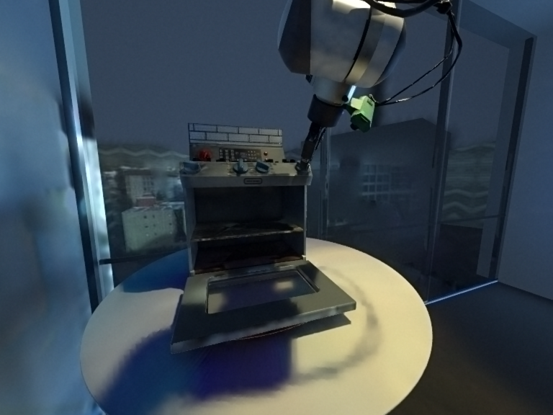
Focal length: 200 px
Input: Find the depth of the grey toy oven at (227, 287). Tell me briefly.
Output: About 52.5 cm.
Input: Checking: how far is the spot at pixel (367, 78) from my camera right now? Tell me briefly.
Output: I'd say 30.2 cm.
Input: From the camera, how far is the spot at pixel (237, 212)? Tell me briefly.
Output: 81.1 cm from the camera.
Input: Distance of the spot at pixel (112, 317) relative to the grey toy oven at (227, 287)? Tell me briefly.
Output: 27.0 cm
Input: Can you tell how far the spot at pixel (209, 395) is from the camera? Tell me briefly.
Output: Roughly 30.2 cm from the viewpoint.
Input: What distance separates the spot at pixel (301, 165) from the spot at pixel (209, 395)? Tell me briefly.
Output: 49.5 cm or so.
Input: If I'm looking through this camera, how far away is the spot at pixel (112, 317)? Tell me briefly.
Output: That's 47.4 cm.
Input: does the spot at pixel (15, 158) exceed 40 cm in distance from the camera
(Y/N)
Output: Y
